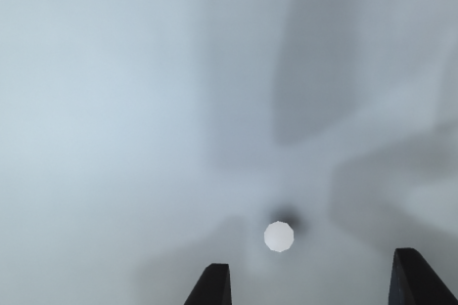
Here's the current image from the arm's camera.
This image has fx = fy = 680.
Operator: What's the remaining forward stroke to the small white round disc?
Robot: 1.8 centimeters
Operator: From where this photo was taken, how far away is the spot at (389,121)?
Robot: 12.0 centimeters
Operator: find the forward offset of the spot at (180,236) from the fingertips along the approach axis
Robot: 2.4 centimeters
Operator: Lateral offset, tool tip to the small white round disc?
Robot: left: 0.5 centimeters
